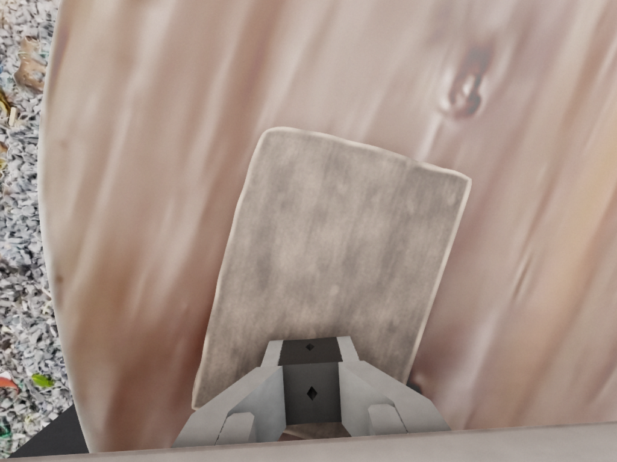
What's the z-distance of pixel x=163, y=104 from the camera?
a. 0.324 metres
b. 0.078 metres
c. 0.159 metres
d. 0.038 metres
b
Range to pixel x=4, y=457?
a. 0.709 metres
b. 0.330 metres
a
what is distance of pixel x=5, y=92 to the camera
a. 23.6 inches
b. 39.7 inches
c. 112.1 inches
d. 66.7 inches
a
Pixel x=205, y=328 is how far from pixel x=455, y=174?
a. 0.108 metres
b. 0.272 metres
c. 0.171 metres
a
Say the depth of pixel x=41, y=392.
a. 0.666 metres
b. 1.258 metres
a
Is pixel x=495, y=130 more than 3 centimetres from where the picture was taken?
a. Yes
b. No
a
